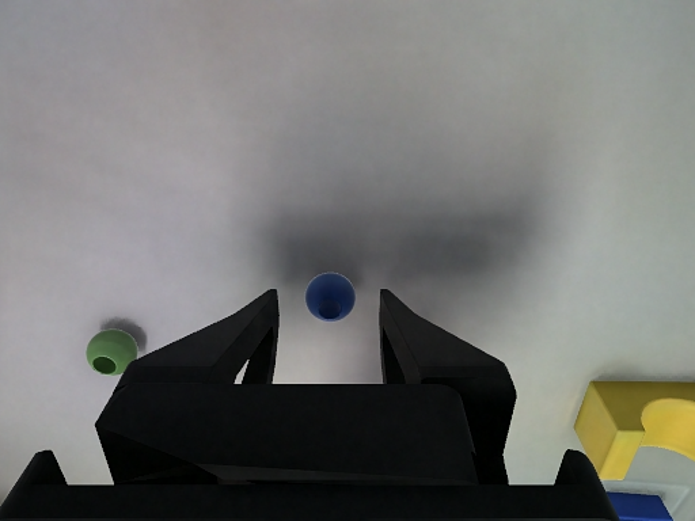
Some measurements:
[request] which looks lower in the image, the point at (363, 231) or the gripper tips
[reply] In the image, the gripper tips appear lower than the point at (363, 231).
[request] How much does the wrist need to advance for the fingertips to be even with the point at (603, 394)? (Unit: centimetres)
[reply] Roughly 0.5 cm.
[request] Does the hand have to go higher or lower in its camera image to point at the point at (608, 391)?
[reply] I'd say down.
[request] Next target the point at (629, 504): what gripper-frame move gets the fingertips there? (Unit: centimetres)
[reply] 14.9 cm to the right, 13.0 cm down and 0.7 cm forward.
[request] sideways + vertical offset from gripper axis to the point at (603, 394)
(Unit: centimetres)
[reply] Go 11.5 cm to the right and 5.1 cm down.
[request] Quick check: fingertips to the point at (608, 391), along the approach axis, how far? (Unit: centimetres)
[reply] Looks like 0.7 cm.
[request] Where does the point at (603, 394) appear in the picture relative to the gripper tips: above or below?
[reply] The point at (603, 394) appears below the gripper tips in the picture.
